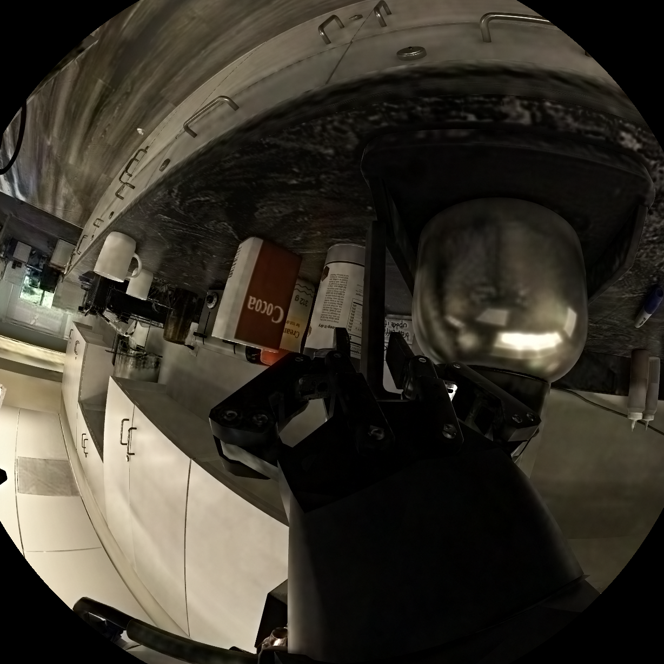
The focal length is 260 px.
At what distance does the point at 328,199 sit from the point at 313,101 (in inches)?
4.19

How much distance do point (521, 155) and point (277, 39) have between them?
0.791m

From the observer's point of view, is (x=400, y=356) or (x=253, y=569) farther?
(x=253, y=569)

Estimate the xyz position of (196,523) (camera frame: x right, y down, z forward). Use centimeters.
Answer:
(-33.9, 48.1, 47.1)

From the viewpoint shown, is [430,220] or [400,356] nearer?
[400,356]

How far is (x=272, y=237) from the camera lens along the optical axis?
34.0 cm

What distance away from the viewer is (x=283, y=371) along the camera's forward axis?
0.110 metres

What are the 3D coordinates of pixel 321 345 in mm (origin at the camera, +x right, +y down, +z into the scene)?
(-11, 16, 296)

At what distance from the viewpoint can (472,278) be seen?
0.145 meters

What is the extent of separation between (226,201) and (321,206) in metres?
0.115

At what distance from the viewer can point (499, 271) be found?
133 millimetres

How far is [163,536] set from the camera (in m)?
0.522

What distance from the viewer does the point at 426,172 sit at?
0.475 feet

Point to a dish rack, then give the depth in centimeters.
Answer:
(143, 311), 97.5 centimeters

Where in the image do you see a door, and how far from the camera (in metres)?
[114,507], 0.724 metres

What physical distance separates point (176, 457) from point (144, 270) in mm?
574

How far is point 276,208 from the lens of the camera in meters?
0.264

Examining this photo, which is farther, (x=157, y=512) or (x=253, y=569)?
(x=157, y=512)

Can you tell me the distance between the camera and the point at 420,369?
0.398ft
